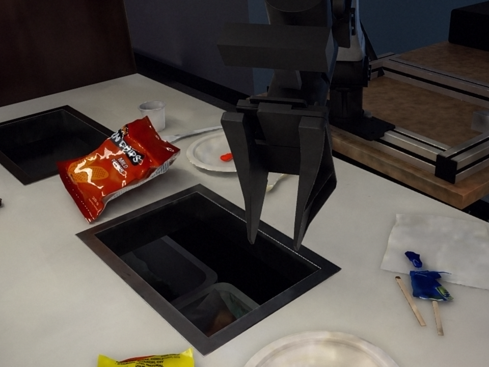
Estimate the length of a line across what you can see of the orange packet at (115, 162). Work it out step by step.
Physical span ≈ 14.3 cm
Edge pixels: (69, 194), (158, 134)
Span in the image = sqrt((158 - 69)^2 + (194 - 134)^2) = 107 px
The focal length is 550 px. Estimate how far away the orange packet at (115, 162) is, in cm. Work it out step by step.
Distance from the camera = focal length * physical span / span in the image = 550 * 14.3 / 107 = 73.5 cm
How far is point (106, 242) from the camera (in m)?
0.71
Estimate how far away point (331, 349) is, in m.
0.51
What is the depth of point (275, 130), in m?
0.48
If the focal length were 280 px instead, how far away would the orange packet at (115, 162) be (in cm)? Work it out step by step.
Distance from the camera = focal length * physical span / span in the image = 280 * 14.3 / 107 = 37.4 cm
